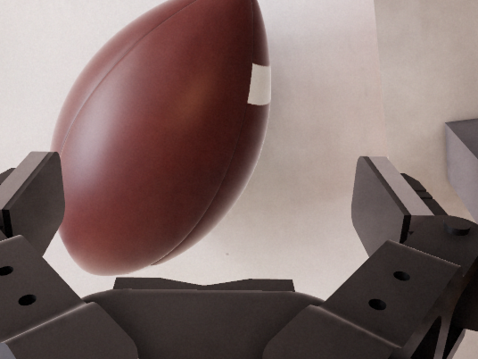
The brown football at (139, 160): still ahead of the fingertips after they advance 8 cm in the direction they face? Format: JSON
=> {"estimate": true}
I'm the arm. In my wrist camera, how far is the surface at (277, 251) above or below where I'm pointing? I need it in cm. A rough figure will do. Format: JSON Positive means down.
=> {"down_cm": 20}
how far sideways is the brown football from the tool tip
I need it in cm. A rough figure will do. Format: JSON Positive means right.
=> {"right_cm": -4}
